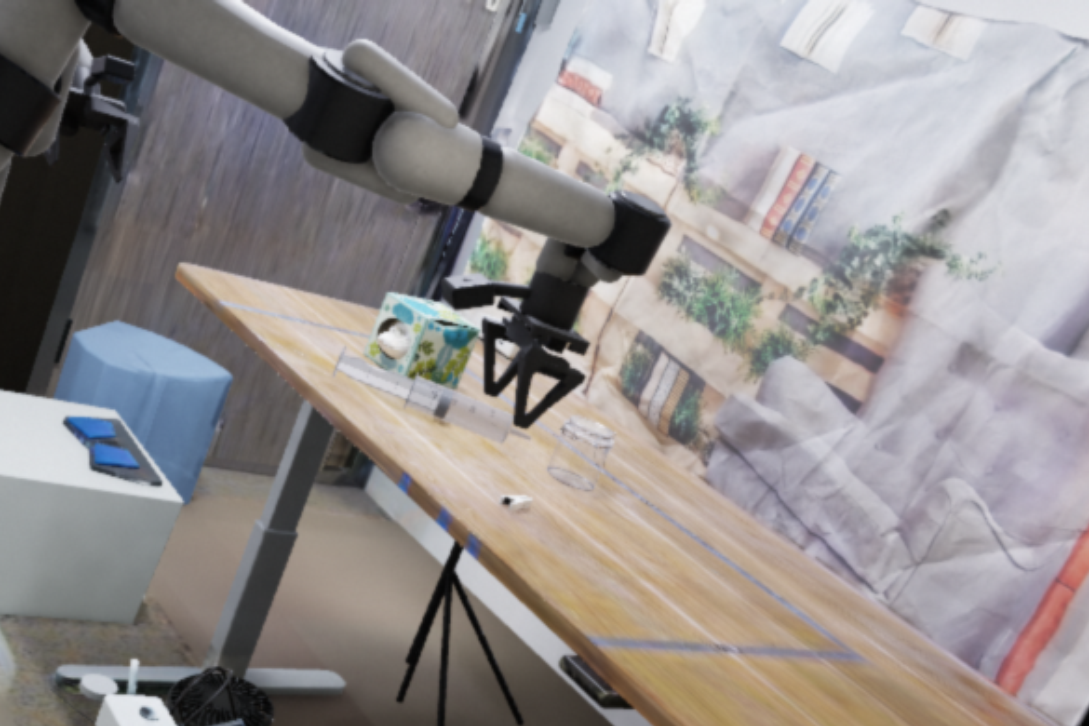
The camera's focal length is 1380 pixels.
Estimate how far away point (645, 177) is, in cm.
254.9
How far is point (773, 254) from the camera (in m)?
2.305
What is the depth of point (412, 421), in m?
2.035
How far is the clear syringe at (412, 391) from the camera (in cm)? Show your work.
Actual span ≈ 29.6 cm
Edges: (339, 359), (517, 437)
Apparent span = sqrt((517 - 339)^2 + (437 - 359)^2) = 194 px
Distance = focal length * actual span / apparent span = 1380 * 29.6 / 194 = 210.6 cm
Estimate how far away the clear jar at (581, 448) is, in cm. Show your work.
Actual span ≈ 10.6 cm
Edges: (566, 485), (593, 421)
Apparent span = sqrt((593 - 566)^2 + (485 - 421)^2) = 69 px
Distance = focal length * actual span / apparent span = 1380 * 10.6 / 69 = 212.0 cm
